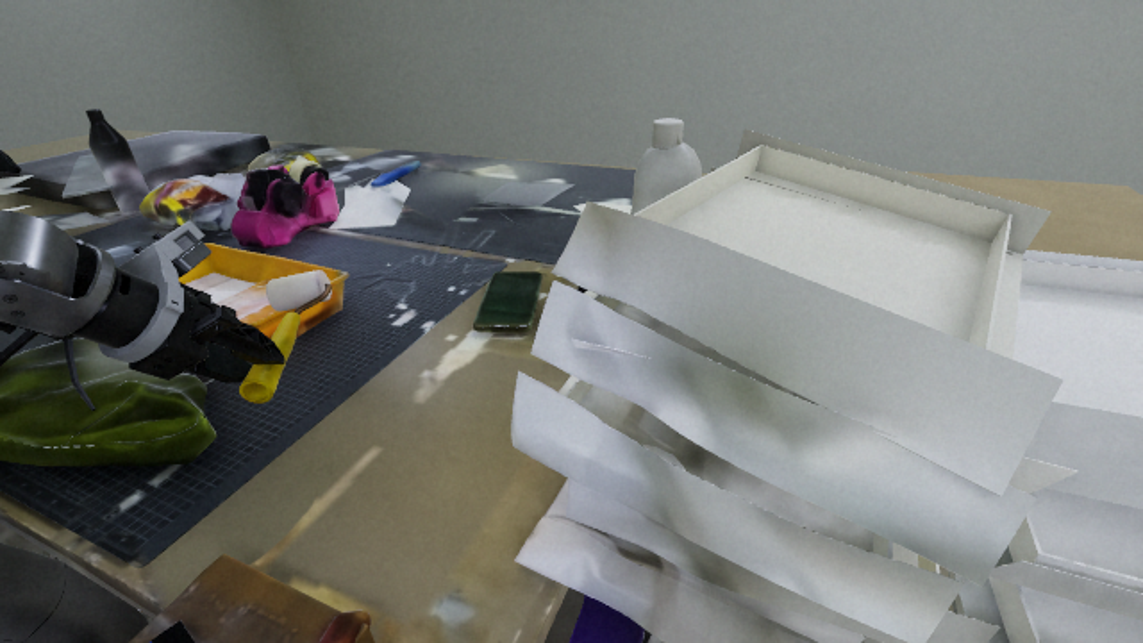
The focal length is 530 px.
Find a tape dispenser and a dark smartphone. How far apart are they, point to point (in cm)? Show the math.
Tape dispenser: pixel (268, 211), depth ≈ 94.0 cm
Dark smartphone: pixel (517, 293), depth ≈ 75.2 cm
Offset across the image ≈ 48.2 cm
Depth offset = 94.0 - 75.2 = 18.8 cm
Distance = √(offset across the image² + depth offset²) = √(48.2² + 18.8²) = 51.7 cm
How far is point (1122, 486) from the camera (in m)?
0.310
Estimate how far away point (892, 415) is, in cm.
25.5
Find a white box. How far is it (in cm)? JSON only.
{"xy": [936, 297], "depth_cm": 36.3}
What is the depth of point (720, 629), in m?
0.363
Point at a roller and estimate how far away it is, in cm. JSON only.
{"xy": [288, 293], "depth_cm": 55.5}
